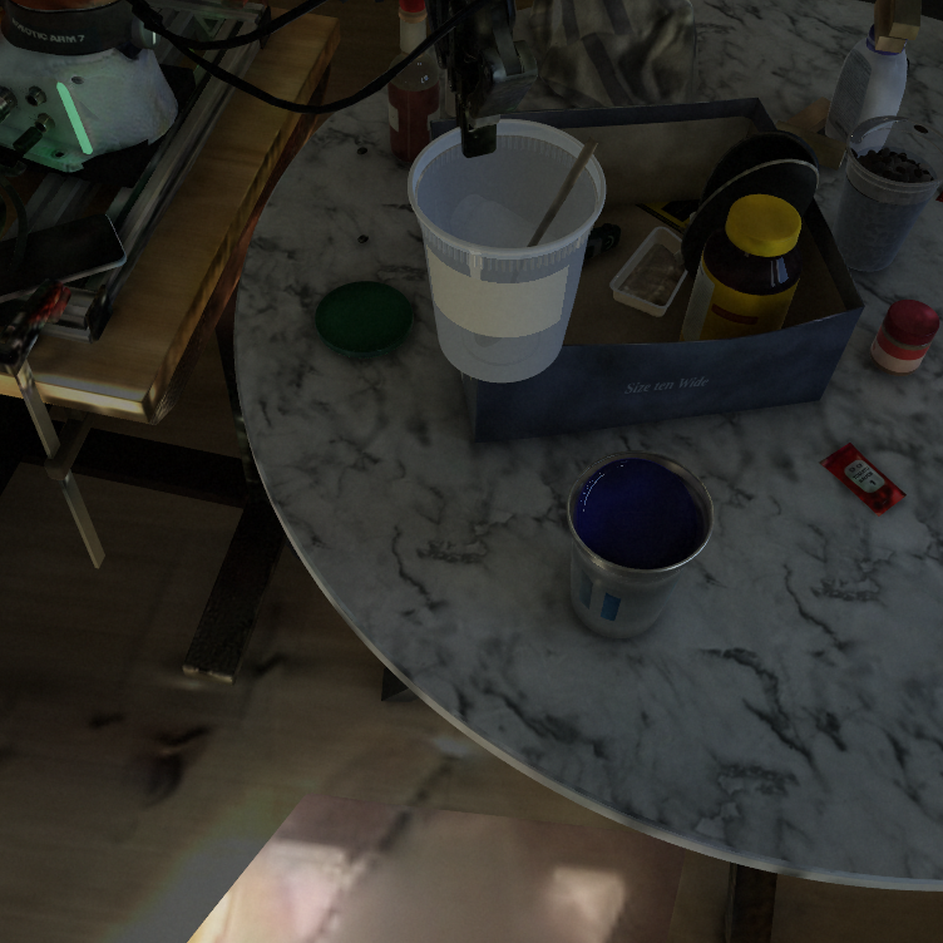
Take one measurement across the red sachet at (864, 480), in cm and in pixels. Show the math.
Real size ~ 6.3 cm
Opposite edges: (834, 452), (892, 506)
Size in the image = sqrt((892 - 834)**2 + (506 - 452)**2) = 79 px
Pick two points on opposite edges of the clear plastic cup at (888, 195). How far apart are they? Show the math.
Real size ~ 8.0 cm
Opposite edges: (846, 166), (918, 216)
Size in the image = sqrt((918 - 846)**2 + (216 - 166)**2) = 88 px
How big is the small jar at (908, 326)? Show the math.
Real size ~ 6.6 cm
Opposite edges: (886, 372), (921, 302)
Size in the image = sqrt((921 - 886)**2 + (372 - 302)**2) = 78 px
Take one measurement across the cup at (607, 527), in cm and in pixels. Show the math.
Real size ~ 9.3 cm
Opposite edges: (566, 500), (680, 576)
Size in the image = sqrt((680 - 566)**2 + (576 - 500)**2) = 137 px
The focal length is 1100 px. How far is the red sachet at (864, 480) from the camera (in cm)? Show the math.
Distance from the camera = focal length * real size / size in the image = 1100 * 6.3 / 79 = 87.7 cm
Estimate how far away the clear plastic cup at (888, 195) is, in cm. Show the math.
Distance from the camera = focal length * real size / size in the image = 1100 * 8.0 / 88 = 100.0 cm
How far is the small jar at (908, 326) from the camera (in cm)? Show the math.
Distance from the camera = focal length * real size / size in the image = 1100 * 6.6 / 78 = 93.1 cm
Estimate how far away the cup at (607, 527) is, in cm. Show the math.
Distance from the camera = focal length * real size / size in the image = 1100 * 9.3 / 137 = 74.7 cm
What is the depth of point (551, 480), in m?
0.89
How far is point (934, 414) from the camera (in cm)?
94.1
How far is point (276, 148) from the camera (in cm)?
119.3
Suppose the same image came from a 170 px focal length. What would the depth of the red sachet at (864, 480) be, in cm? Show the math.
Distance from the camera = focal length * real size / size in the image = 170 * 6.3 / 79 = 13.6 cm
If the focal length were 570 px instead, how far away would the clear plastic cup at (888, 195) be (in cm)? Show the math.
Distance from the camera = focal length * real size / size in the image = 570 * 8.0 / 88 = 51.8 cm
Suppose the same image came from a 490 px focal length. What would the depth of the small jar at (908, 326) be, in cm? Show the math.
Distance from the camera = focal length * real size / size in the image = 490 * 6.6 / 78 = 41.5 cm
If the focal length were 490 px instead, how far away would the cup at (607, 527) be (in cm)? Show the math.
Distance from the camera = focal length * real size / size in the image = 490 * 9.3 / 137 = 33.3 cm
